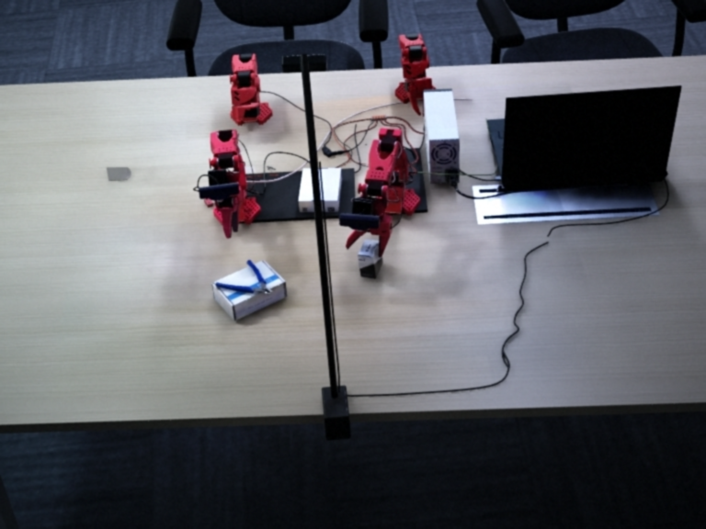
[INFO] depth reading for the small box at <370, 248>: 2.80 meters
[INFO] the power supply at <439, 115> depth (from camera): 3.06 meters
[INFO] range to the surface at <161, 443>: 3.48 meters
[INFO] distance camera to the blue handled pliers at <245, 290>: 2.73 meters
